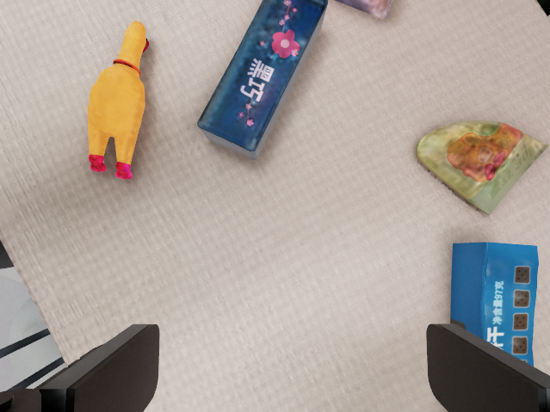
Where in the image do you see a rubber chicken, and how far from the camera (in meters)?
(123, 94), 0.241 meters

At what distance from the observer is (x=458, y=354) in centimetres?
7.2

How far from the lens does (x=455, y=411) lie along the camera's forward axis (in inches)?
2.88

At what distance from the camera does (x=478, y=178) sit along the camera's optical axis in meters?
0.258

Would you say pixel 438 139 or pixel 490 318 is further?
pixel 438 139

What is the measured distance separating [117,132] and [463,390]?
0.286 metres

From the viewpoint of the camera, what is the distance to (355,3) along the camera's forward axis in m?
0.283

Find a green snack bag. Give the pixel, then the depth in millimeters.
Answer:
(460, 156), 261 millimeters

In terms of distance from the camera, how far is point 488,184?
26.0cm

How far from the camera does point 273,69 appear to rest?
0.242 meters

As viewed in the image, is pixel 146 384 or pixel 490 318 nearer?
pixel 146 384

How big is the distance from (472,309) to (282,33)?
296 millimetres

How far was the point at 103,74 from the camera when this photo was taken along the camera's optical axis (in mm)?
240

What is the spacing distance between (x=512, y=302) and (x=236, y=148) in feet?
0.894

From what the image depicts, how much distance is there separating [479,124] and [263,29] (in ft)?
0.739

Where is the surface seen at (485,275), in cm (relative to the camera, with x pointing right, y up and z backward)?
(17.8, -5.9, -23.0)

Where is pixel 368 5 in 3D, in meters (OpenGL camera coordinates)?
(0.096, 0.206, -0.281)

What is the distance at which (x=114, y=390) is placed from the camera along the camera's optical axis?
6.2 cm

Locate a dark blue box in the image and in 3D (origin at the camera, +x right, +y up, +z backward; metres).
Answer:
(275, 27), at (0.001, 0.160, -0.244)

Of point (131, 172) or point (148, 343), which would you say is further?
point (131, 172)
